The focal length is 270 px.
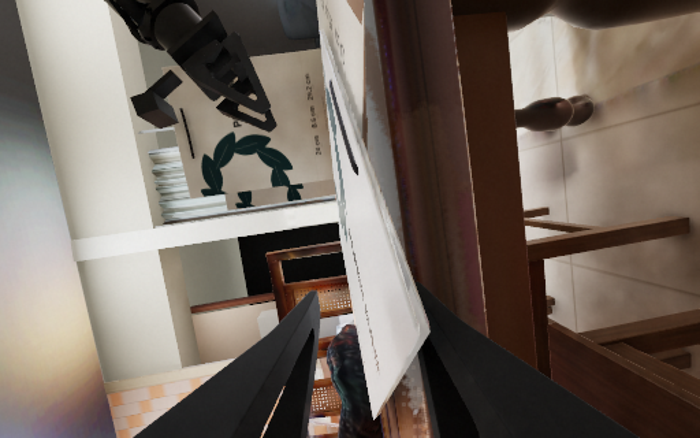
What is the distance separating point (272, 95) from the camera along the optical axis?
19.89 inches

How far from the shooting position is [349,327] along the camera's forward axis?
0.58 metres

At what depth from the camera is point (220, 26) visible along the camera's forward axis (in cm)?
29.6

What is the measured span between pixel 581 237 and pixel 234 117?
75.0cm

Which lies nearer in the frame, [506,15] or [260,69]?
[506,15]

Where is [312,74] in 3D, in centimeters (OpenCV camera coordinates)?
(-7.0, -27.0, 50.6)

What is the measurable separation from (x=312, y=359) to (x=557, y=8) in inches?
13.41

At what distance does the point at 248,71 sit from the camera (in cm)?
29.5

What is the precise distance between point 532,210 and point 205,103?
1.11 metres

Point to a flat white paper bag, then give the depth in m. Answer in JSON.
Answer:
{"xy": [405, 308], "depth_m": 0.070}

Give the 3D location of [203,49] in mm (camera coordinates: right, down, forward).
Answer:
(-153, -175, 280)

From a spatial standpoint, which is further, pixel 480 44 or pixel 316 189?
pixel 316 189

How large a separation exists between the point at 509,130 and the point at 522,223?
0.08 metres

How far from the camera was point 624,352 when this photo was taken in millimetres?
435

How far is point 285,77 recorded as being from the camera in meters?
0.50

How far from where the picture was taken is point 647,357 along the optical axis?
16.37 inches

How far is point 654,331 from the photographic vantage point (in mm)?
465

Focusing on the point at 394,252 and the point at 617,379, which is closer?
the point at 394,252
